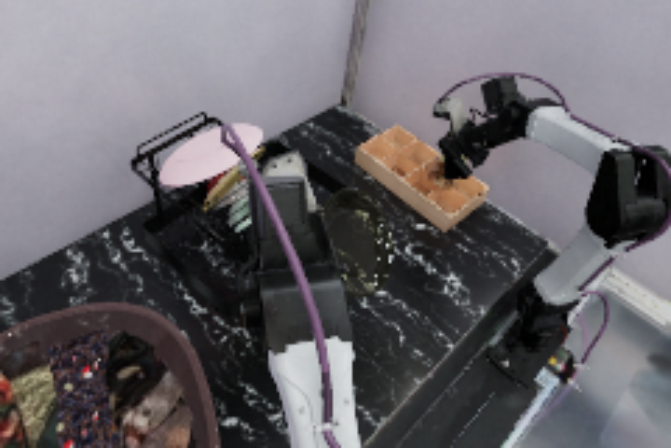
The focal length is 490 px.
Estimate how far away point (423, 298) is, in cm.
103.0
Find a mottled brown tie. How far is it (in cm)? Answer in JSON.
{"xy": [177, 427], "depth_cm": 70.4}
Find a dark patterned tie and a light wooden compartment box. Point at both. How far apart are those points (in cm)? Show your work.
Dark patterned tie: at (82, 432), depth: about 69.1 cm
Light wooden compartment box: at (384, 152), depth: about 132.2 cm
Gap in the image plane: about 68.7 cm
Depth gap = 132.2 - 69.1 = 63.1 cm
Straight-line distance = sqrt(gap in the image plane^2 + depth gap^2) = sqrt(68.7^2 + 63.1^2) = 93.3 cm
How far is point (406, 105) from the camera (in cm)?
138.6
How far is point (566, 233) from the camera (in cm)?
119.3
